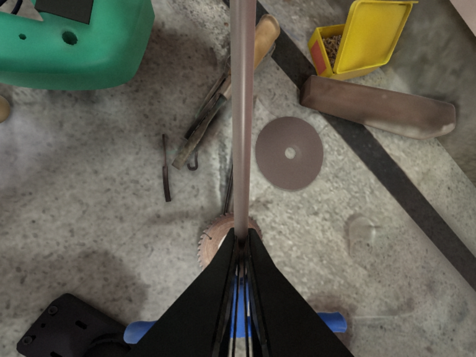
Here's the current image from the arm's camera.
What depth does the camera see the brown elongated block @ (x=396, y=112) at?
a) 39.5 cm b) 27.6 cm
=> b
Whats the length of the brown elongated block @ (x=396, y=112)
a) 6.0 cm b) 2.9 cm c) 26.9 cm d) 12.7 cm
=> c
